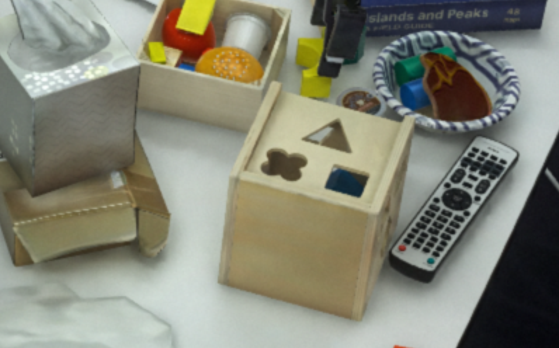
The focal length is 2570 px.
Operator: What's the as-the-crow-flies distance from the grey patterned tissue box at 70,54 to the wooden shape sorter box at 312,244?
1: 0.15m 2: 0.95m 3: 0.28m 4: 0.52m
Robot: 3
Operator: What distance is the brown cardboard box at 38,225 from the camera at?
1: 2.37m 2: 1.21m 3: 0.61m
Robot: 1
Operator: What is the direct line distance between the brown cardboard box at 38,225 and the spot at 49,274?
1: 0.08m 2: 0.05m
Robot: 2
Operator: Say the depth of the spot at 198,125.
1: 1.43m 2: 2.56m
Robot: 2
Operator: Using depth, how far is the spot at 422,101 from the spot at 464,31?
1: 0.16m 2: 0.10m 3: 0.06m
Robot: 1
Operator: What depth would a depth sensor at the camera report for the wooden shape sorter box at 312,244?
1: 1.43m 2: 2.34m
Robot: 2
Operator: what depth is the spot at 422,101 at
1: 10.24m 2: 2.58m 3: 5.14m
Robot: 2
